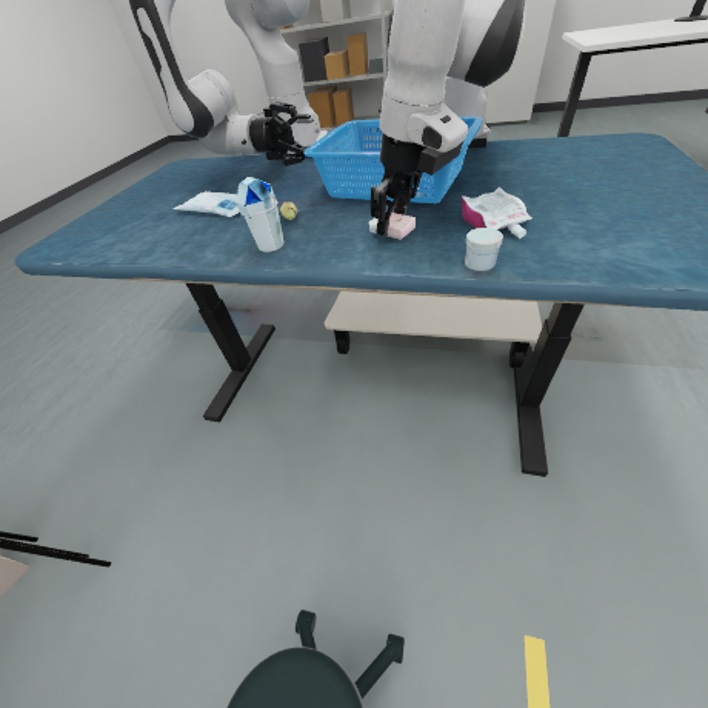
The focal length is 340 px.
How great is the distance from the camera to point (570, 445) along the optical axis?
3.602 ft

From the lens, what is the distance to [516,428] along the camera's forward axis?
1.163 meters

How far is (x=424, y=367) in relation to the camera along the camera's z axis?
4.625 feet

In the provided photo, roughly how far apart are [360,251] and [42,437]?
1.578 meters

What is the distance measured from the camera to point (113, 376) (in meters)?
1.591

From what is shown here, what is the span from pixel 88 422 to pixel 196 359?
48.8 cm

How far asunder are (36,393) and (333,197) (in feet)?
5.573

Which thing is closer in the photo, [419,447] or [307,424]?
[419,447]

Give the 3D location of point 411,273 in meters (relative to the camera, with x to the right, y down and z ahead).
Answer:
(0.095, -0.133, 0.575)

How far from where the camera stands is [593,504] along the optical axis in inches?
38.01

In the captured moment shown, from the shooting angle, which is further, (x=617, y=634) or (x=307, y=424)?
(x=307, y=424)

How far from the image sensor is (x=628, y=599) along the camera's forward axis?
805 mm

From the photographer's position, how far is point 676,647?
73.7 cm

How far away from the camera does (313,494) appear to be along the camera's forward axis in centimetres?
107.8

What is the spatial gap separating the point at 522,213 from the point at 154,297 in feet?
6.762

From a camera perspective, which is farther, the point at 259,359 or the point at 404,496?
the point at 259,359

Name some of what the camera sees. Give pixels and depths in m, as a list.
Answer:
- white jar (479, 263): 0.546 m
- white cup (265, 234): 0.660 m
- white wipes bag (225, 200): 0.858 m

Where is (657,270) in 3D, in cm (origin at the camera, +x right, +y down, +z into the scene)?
(44.6, -12.1, 50.6)
